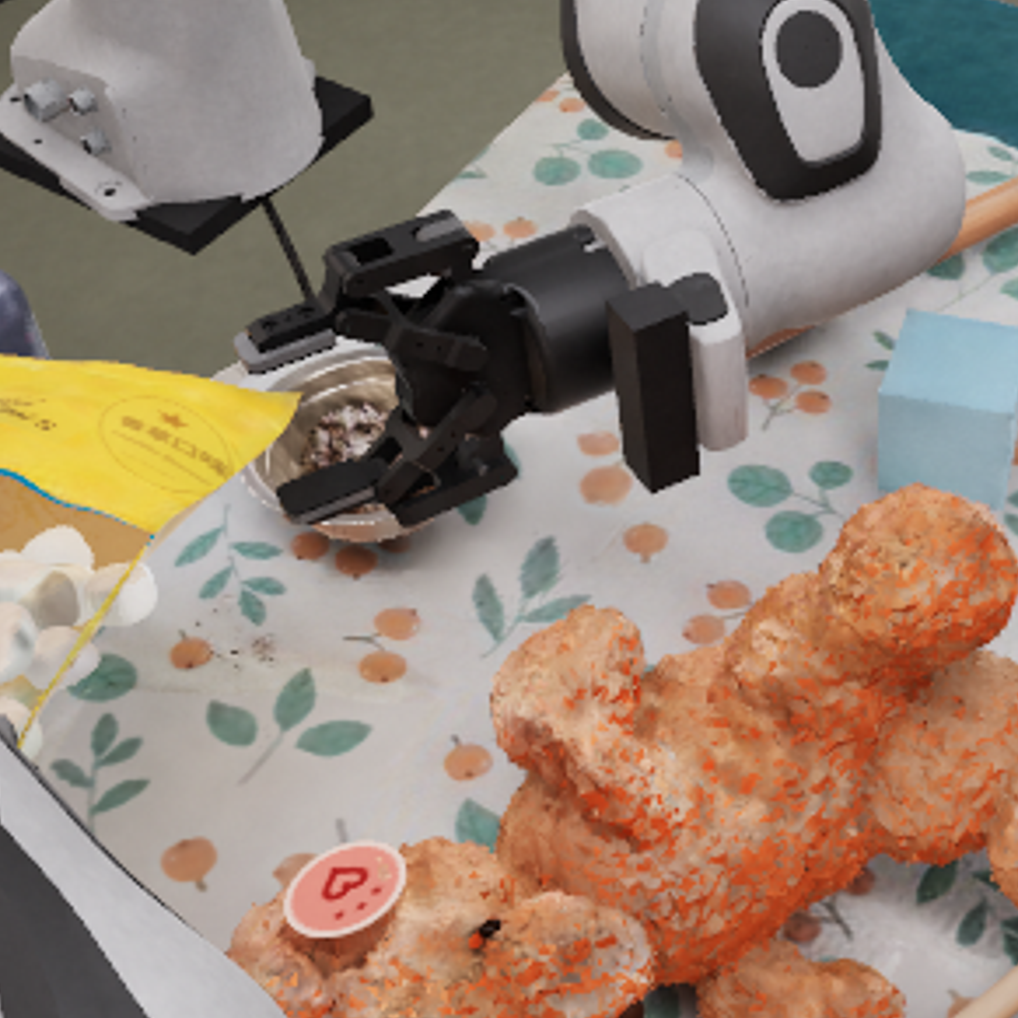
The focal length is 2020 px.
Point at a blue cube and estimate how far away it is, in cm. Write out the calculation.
Pixel: (974, 379)
Endpoints: (878, 396), (1017, 420)
Span in pixels = √((1017 - 878)² + (420 - 396)²) = 141 px
Actual span ≈ 7.2 cm
Distance from the camera = focal length · actual span / span in pixels = 2020 · 7.2 / 141 = 103.1 cm
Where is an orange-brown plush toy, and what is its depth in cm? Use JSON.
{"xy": [890, 736], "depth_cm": 85.0}
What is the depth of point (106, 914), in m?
0.452
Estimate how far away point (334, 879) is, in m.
0.803
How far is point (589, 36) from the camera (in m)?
0.943
